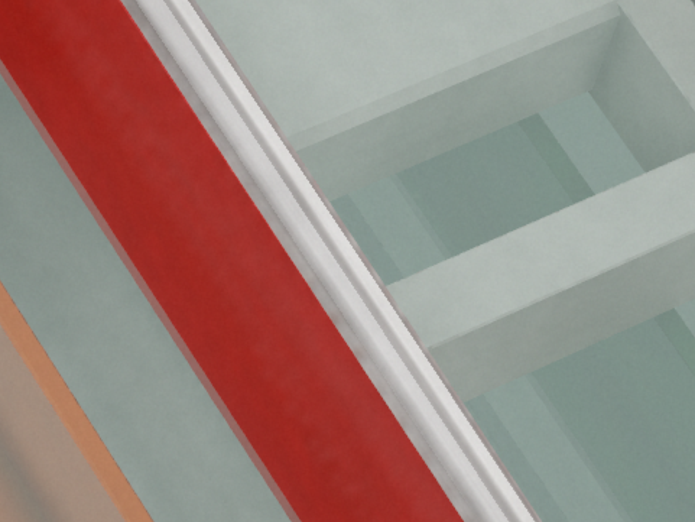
Give me the depth of the spot at pixel (x=285, y=469). Give it in centimeters.
Answer: 63.8 cm or so.
Figure out whether the spot at pixel (x=503, y=480) or the spot at pixel (x=330, y=440) is nearer the camera.
Answer: The spot at pixel (x=503, y=480), I think.
Could you estimate how far the spot at pixel (x=211, y=328) is from the camera? Give it in centimeters.
Answer: It's about 64.2 cm away.
For this image, determine the depth of the spot at pixel (x=136, y=120). Give it in centimeters.
Answer: Estimated at 63.8 cm.
Taking depth into account, what's the distance between the spot at pixel (x=285, y=469) and the spot at pixel (x=211, y=328)? Give it in centimeters.
Answer: Roughly 2.0 cm.
Does the spot at pixel (x=393, y=430) sit beyond the 40 cm mark from the camera? (yes/no)
Answer: Yes.
i need the depth for the spot at pixel (x=331, y=448)
Give it in centimeters.
Answer: 62.4 cm or so.
